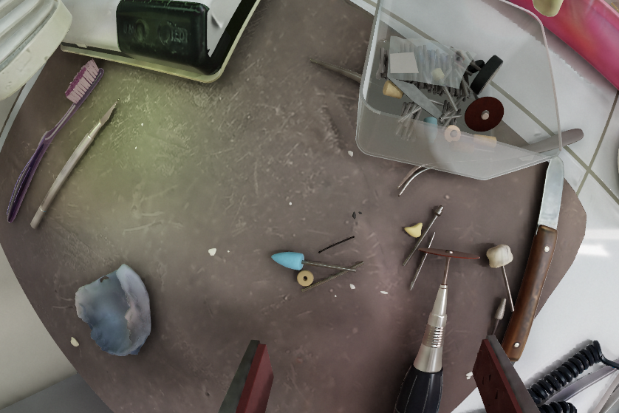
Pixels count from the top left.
**Question:** If the gripper moves 20 cm in the direction it points, is it still short of the metal carving instrument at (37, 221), or not? Write 1 for yes and 0 for no.
**Answer:** 0

**Question:** how much do i slide the jaws over and up or down so they're lined up on the rotary grinding handpiece at (417, 395)
**Answer:** Right 2.8 cm, down 5.5 cm

**Question:** Moving forward 4 cm along where it's aimed, does the hand stay short of the rotary grinding handpiece at (417, 395)? Write 1 for yes and 0 for no.
**Answer:** 0

**Question:** Which direction and how far sideways to align the fingertips with the black coiled handpiece cord at (572, 363)?
**Answer:** Right 14.9 cm

**Question:** What is the two-direction offset between the gripper axis and the metal carving instrument?
**Answer:** Left 29.4 cm, up 1.7 cm

